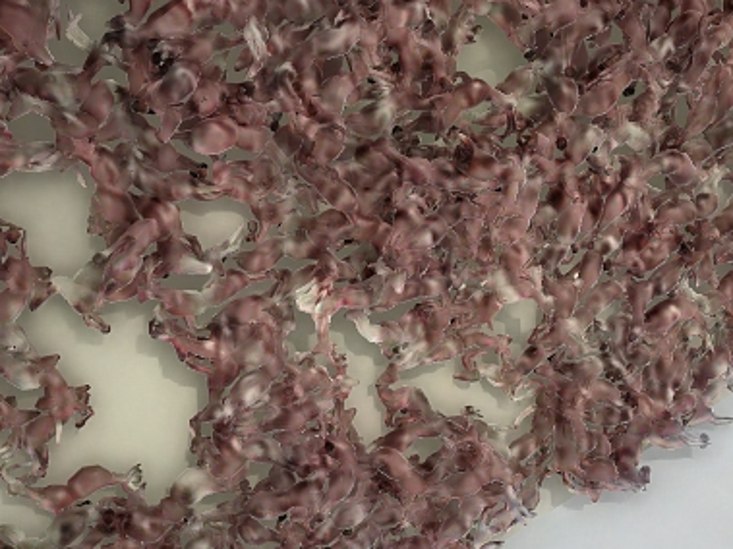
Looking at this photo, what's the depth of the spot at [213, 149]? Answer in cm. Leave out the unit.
32.8
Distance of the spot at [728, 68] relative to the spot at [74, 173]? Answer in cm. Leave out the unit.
29.3
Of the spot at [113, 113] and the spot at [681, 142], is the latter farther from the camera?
Yes
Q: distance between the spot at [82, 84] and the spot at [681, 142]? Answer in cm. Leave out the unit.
26.9
